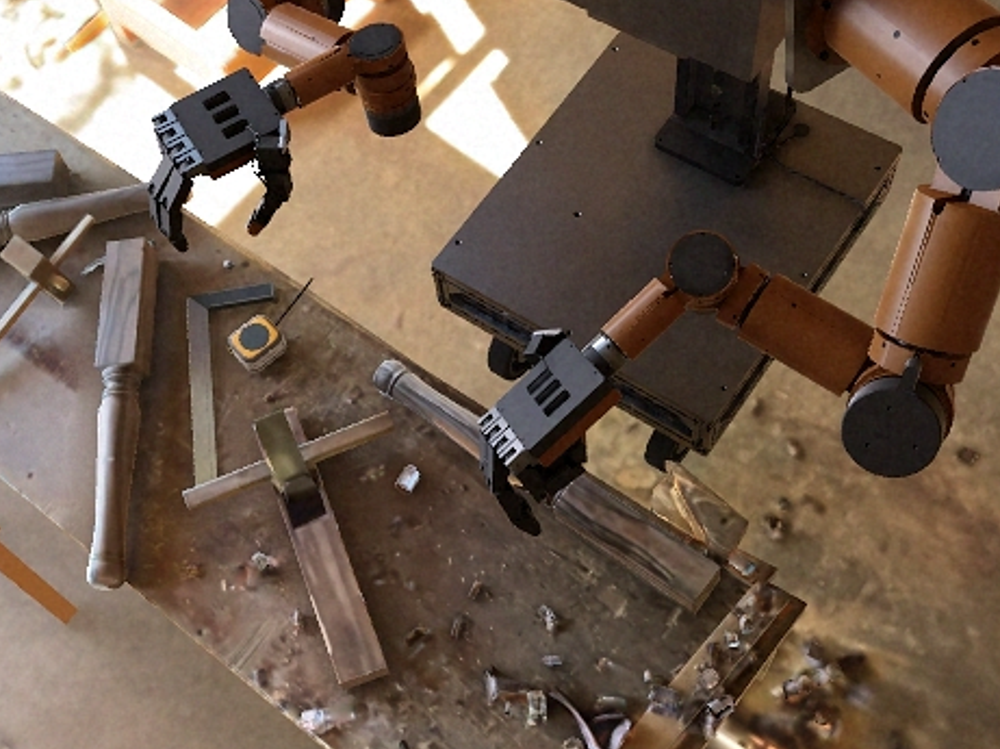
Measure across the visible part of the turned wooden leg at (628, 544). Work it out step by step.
Actual size ≈ 6.5 cm
Edge pixels: (617, 562), (646, 518)
Size in the image = √((646 - 617)² + (562 - 518)²) = 53 px
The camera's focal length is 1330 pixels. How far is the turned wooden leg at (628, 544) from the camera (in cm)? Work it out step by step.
Distance = focal length × actual size / size in the image = 1330 × 6.5 / 53 = 163.1 cm
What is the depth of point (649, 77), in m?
2.322
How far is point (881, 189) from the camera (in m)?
2.235
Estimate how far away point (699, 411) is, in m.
2.023
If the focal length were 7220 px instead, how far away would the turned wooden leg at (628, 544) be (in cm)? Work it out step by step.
Distance = focal length × actual size / size in the image = 7220 × 6.5 / 53 = 885.5 cm
